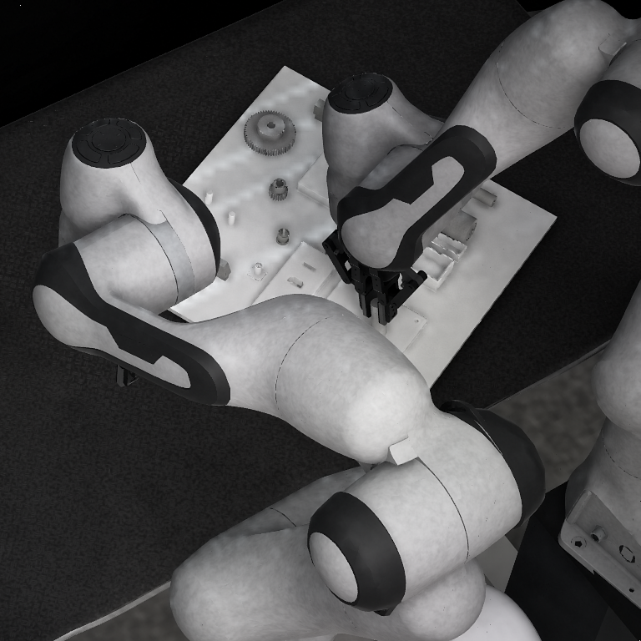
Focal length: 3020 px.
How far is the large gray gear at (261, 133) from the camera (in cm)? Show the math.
Physical span ~ 6.3 cm
Opposite edges: (243, 133), (296, 133)
Span in the image = 296 - 243 = 53 px
Distance = focal length * physical span / span in the image = 3020 * 6.3 / 53 = 359.0 cm
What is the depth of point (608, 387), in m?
3.003
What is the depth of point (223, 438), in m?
3.369
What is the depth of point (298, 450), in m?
3.370
